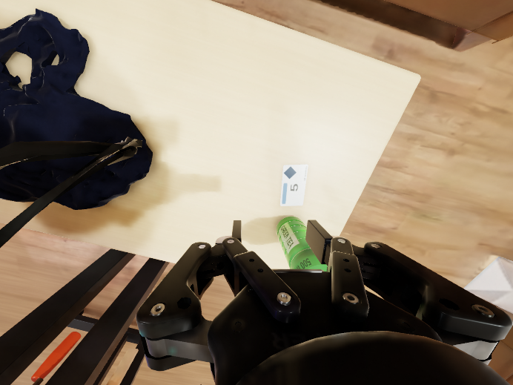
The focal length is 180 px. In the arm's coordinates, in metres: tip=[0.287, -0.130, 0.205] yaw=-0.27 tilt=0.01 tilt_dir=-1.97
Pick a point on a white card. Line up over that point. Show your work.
White card: pixel (296, 174)
Spot straight below the gripper: (256, 182)
Offset right in the picture ≈ 0.078 m
Offset up in the picture ≈ 0.017 m
Picture right, in the arm's axes = (cos(yaw), sin(yaw)) = (cos(-0.27), sin(-0.27)) = (0.964, -0.267)
Picture up, in the arm's axes = (-sin(yaw), cos(yaw)) = (0.267, 0.964)
Move = offset right × picture right + offset up × picture up = 0.078 × (0.964, -0.267) + 0.017 × (0.267, 0.964) = (0.080, -0.004) m
New position = tip + move = (0.287, -0.130) + (0.080, -0.004) = (0.367, -0.134) m
Distance to move = √(0.080² + (-0.004)²) = 0.080 m
Lined up before the move (within 0.02 m)? 0.080 ≥ 0.02, so no
